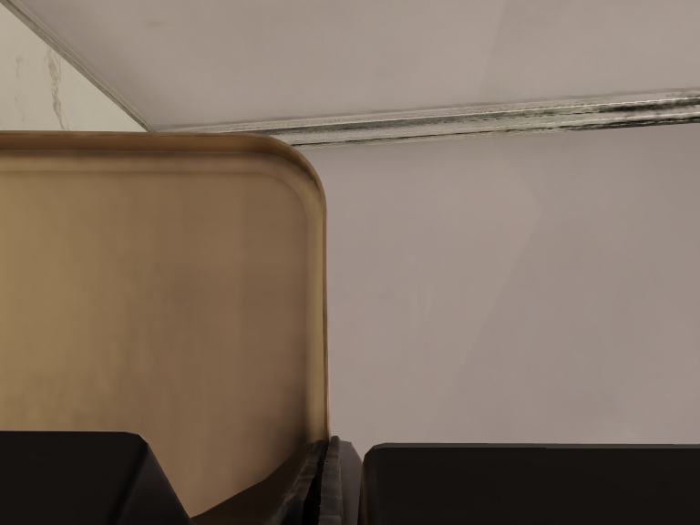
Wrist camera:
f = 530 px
(1) How far does pixel column 294, row 139 lie from the point of view of this shot in cm? Digits only.
Solution: 67.6
(2) Tell me the distance from the viewpoint to pixel column 243, row 229. Report lengths in cm. Digits only.
Solution: 15.7
(3) Range to pixel column 185, row 490 in cm? Digits only.
Solution: 13.9
(4) In the actual world, pixel column 265, row 447 is how far from pixel column 11, row 53 in cm? Digits only.
Solution: 42.4
(5) how far away is pixel column 121, row 223 from the camera in this shot
Report lengths in cm. Digits only.
Solution: 15.7
(6) depth check: pixel column 265, row 447 vs pixel column 11, row 53, which is farther
Solution: pixel column 11, row 53
(7) Depth to pixel column 1, row 103, please. Report lengths in cm. Digits only.
Solution: 40.4
(8) Distance from pixel column 185, row 490 to pixel column 243, row 229 in cm? Digits only.
Solution: 7.3
